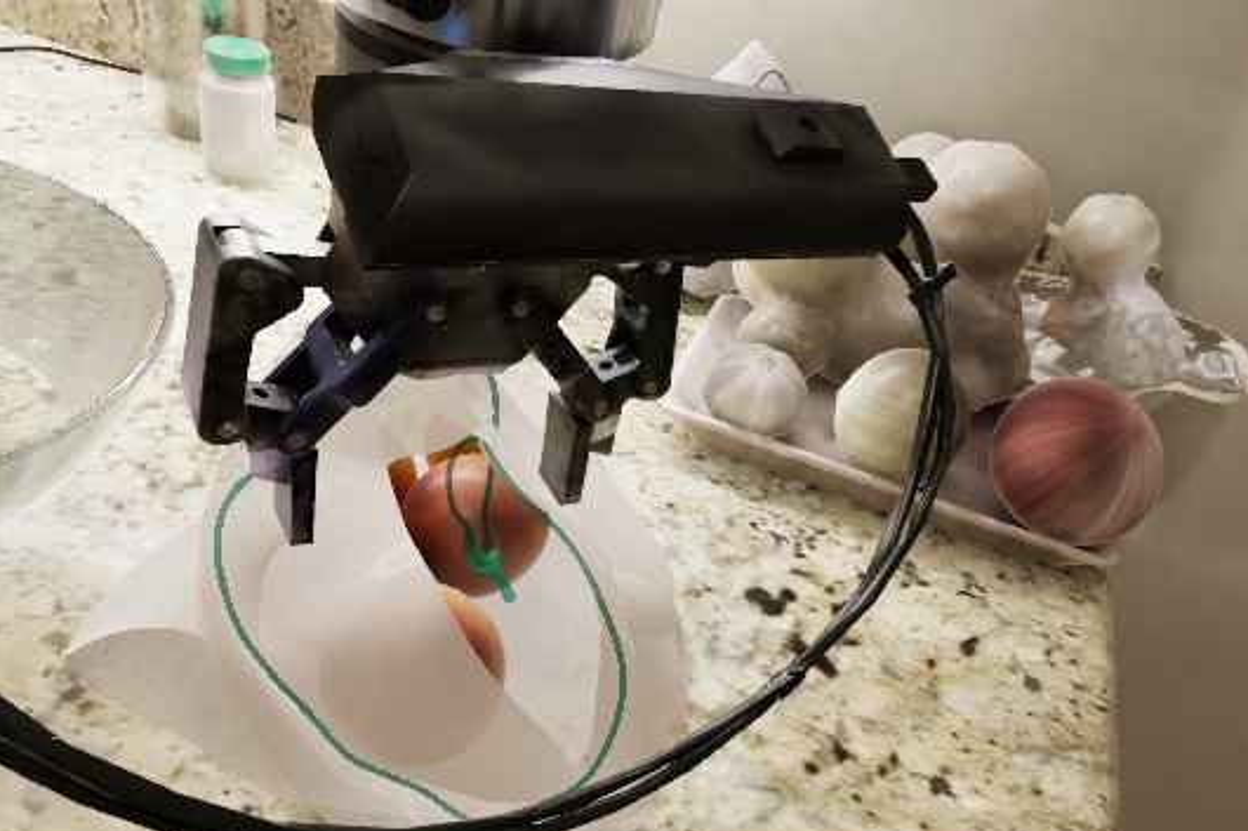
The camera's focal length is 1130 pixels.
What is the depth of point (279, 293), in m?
0.301
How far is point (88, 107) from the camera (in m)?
0.839
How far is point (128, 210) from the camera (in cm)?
73.1
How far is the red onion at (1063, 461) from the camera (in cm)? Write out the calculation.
Actual size ≈ 9.2 cm
Endpoints: (988, 461), (1162, 461)
Apparent size = 1162 - 988 = 174 px
Distance from the camera = focal length * actual size / apparent size = 1130 * 9.2 / 174 = 59.7 cm
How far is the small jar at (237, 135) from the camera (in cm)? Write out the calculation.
Actual size ≈ 7.3 cm
Endpoints: (237, 75), (237, 183)
Apparent size = 183 - 75 = 108 px
Distance from the camera = focal length * actual size / apparent size = 1130 * 7.3 / 108 = 76.4 cm
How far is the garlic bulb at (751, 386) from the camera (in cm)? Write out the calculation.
Actual size ≈ 5.8 cm
Endpoints: (708, 369), (803, 407)
Apparent size = sqrt((803 - 708)^2 + (407 - 369)^2) = 102 px
Distance from the camera = focal length * actual size / apparent size = 1130 * 5.8 / 102 = 64.3 cm
